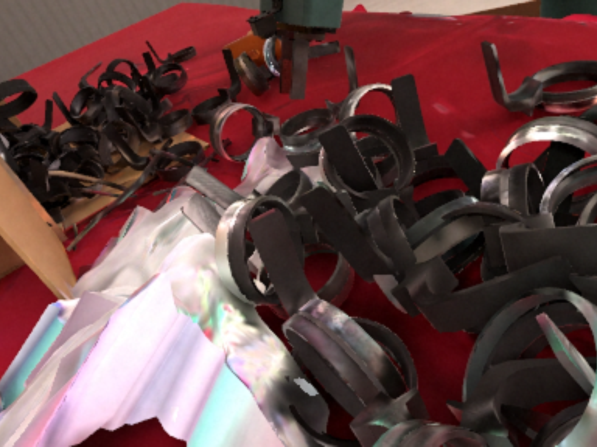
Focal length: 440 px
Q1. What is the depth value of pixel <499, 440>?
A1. About 16.5 centimeters

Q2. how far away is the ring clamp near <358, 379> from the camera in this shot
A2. About 19.3 centimeters

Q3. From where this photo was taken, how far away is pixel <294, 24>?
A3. About 46.5 centimeters

